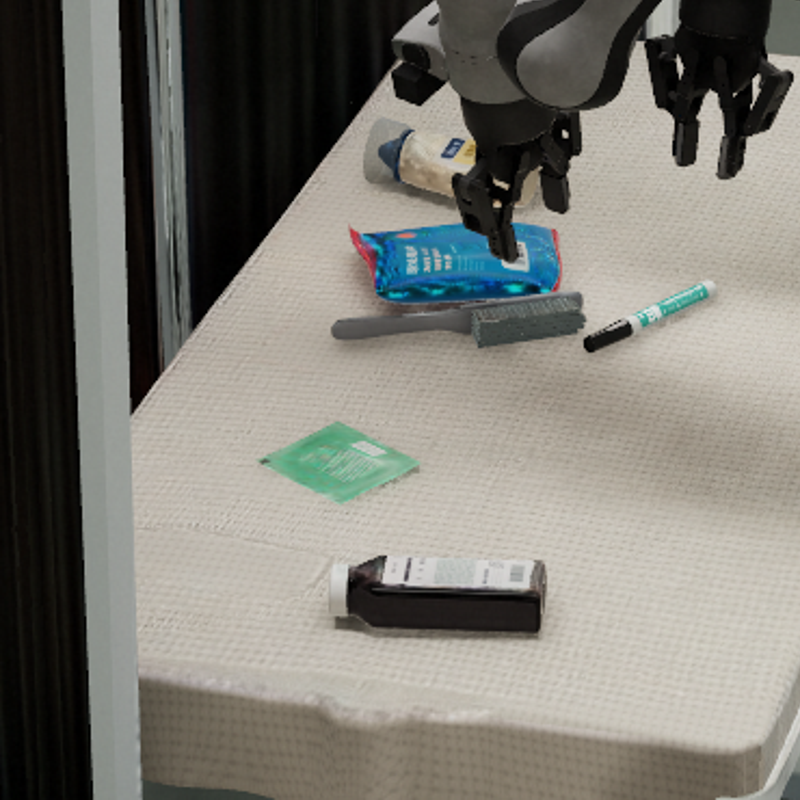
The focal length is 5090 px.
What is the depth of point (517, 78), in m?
3.82
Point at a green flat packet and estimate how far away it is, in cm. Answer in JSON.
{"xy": [323, 465], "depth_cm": 398.8}
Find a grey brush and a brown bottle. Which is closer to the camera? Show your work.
Grey brush: at (485, 316), depth ≈ 418.5 cm
Brown bottle: at (481, 602), depth ≈ 375.3 cm
Comparison: 375.3 < 418.5
Answer: brown bottle
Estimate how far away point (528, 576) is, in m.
3.77
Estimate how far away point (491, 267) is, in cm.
425.2
